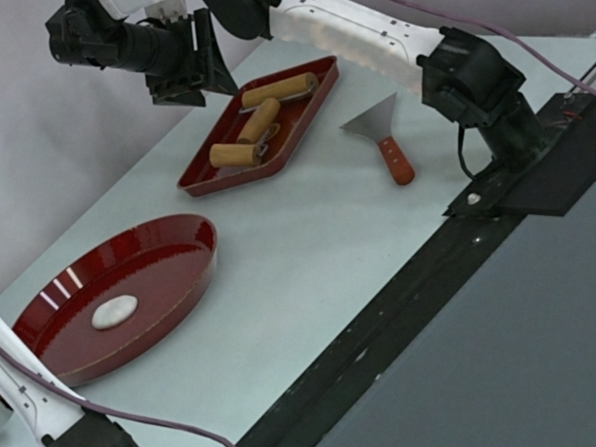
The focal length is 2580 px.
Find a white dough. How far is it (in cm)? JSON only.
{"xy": [104, 320], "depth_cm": 308.0}
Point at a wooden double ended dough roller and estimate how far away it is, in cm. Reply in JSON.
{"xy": [286, 90], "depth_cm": 331.5}
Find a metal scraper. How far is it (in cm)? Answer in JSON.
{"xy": [393, 156], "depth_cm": 300.8}
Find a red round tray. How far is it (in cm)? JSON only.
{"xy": [53, 318], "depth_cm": 318.5}
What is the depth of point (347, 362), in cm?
268.2
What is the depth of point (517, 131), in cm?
277.8
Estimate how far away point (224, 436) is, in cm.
271.1
